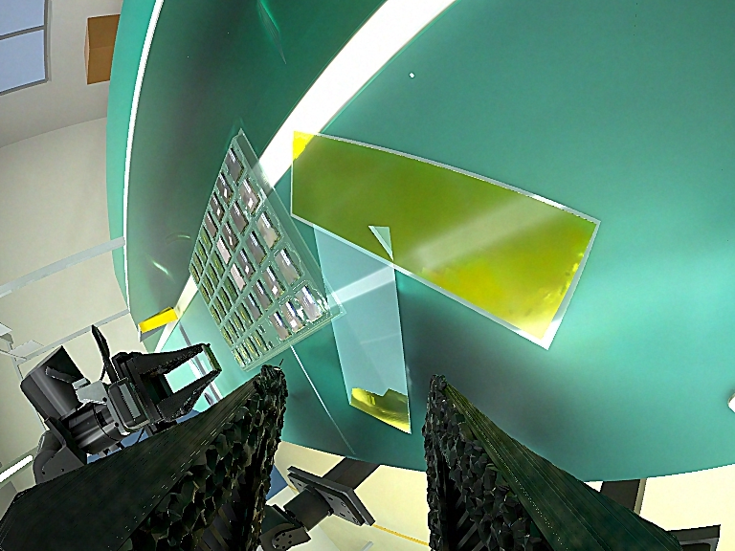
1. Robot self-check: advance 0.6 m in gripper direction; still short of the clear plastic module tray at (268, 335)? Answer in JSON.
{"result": false}
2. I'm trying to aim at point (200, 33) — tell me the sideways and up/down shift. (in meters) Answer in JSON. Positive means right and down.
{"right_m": -0.205, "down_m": -0.207}
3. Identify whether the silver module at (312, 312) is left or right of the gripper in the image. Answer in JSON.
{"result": "left"}
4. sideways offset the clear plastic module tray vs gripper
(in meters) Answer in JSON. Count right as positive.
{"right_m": -0.123}
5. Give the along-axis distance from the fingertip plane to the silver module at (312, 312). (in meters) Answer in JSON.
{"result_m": 0.189}
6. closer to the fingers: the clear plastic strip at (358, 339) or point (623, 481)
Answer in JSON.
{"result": "clear plastic strip at (358, 339)"}
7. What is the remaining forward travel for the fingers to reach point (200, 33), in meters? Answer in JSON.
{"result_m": 0.326}
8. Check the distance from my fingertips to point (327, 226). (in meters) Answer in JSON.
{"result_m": 0.184}
